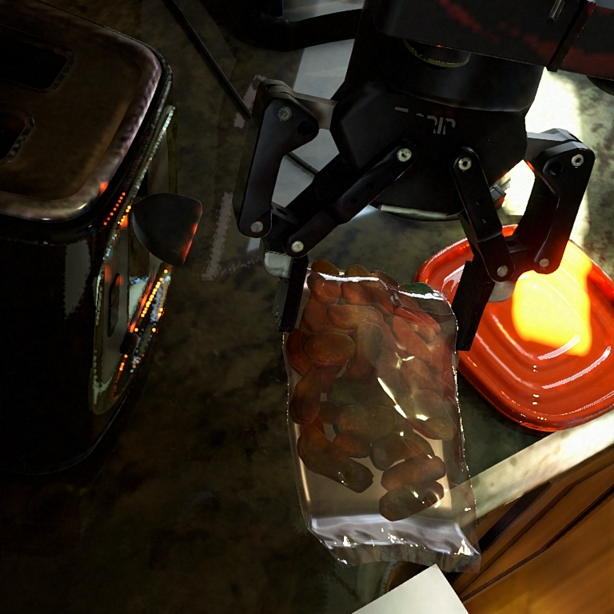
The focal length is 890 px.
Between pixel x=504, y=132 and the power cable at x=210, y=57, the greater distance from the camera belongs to the power cable at x=210, y=57.
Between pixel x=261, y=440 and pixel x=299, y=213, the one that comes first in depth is pixel x=299, y=213.
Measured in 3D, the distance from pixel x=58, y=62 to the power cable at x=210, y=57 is 30 centimetres.
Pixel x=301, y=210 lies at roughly 38 centimetres from the camera.
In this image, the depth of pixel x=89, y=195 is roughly 37 centimetres.
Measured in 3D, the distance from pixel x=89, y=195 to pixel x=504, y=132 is 17 centimetres.
